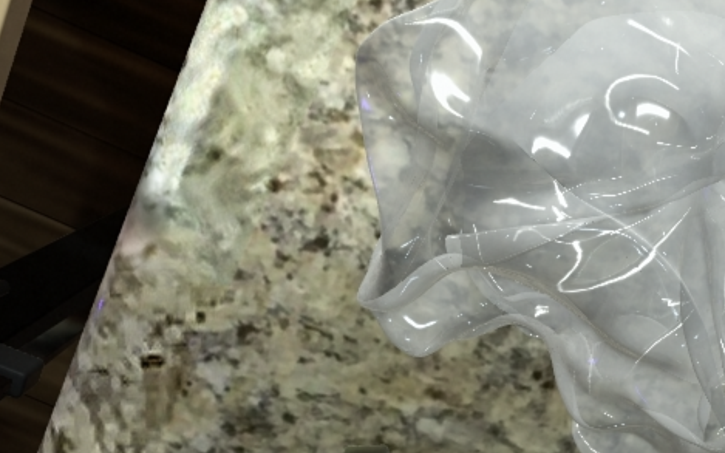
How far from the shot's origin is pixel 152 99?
1278mm

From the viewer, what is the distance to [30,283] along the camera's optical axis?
781 millimetres

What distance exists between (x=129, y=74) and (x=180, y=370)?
3.231 ft

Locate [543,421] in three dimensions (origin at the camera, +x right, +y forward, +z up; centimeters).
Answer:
(6.8, 34.5, -7.3)

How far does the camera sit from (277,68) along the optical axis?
1.085 ft

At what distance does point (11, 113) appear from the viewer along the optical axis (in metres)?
1.30

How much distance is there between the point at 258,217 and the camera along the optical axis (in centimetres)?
34.2

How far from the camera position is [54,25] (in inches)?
50.11

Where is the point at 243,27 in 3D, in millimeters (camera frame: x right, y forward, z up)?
(-41, 329, 70)

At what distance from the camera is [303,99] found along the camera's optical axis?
13.06 inches

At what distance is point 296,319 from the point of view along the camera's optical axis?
34.7 centimetres

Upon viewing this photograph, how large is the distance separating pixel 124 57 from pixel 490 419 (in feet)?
3.40

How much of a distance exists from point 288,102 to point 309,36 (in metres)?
0.03

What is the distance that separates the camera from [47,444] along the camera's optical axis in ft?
1.21

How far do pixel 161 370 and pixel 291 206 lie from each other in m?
0.08

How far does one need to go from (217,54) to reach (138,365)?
0.395ft

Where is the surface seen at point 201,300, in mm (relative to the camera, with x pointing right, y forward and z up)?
(-59, 350, -28)

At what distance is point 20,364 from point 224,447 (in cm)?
18.4
